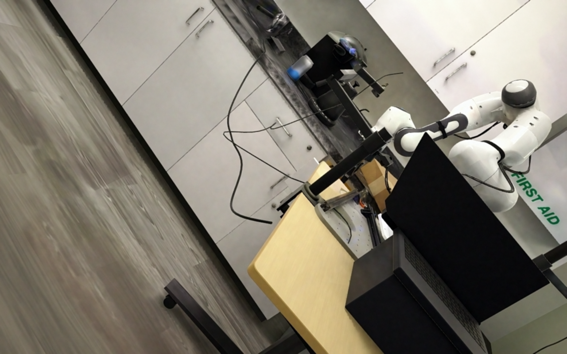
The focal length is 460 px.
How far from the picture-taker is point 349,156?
4.093 ft

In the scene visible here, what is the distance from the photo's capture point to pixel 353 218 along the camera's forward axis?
4.720 feet

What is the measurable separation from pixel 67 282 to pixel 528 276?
1.420 m

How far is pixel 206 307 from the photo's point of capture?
6.752 ft

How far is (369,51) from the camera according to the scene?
2.506 m

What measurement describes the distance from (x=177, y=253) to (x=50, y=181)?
0.633m

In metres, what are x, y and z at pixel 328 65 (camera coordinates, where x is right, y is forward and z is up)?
(0.230, 2.331, 0.564)

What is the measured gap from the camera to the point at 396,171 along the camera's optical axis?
249.6cm

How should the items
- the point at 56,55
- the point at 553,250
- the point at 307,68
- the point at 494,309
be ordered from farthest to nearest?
1. the point at 56,55
2. the point at 307,68
3. the point at 553,250
4. the point at 494,309

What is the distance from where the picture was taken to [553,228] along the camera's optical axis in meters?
2.138

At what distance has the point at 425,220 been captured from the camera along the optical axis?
1.131 meters

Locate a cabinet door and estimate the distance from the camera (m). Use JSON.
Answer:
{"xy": [194, 102], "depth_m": 2.229}

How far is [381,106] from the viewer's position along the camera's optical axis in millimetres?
2509

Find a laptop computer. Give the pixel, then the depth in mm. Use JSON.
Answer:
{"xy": [479, 264], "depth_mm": 1127}

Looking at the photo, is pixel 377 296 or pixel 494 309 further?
pixel 494 309

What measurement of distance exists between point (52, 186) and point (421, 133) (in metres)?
1.413

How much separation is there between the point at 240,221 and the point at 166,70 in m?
0.829

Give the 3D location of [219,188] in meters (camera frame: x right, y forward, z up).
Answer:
(-0.307, 2.221, -0.057)

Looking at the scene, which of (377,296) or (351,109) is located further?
(351,109)
